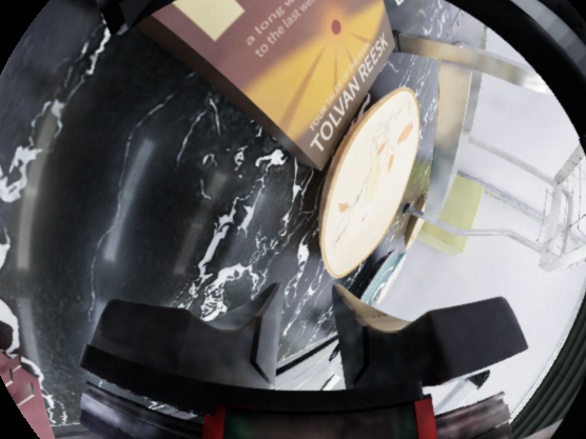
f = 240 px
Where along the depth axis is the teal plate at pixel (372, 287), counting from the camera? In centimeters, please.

53.5

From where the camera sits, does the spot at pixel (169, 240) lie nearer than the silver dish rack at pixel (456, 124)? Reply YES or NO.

YES

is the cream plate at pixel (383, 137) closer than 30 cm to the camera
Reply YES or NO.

YES

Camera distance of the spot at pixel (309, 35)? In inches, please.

3.4

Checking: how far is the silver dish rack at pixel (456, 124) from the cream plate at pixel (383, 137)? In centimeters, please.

8.8

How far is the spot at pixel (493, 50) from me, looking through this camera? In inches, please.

11.0

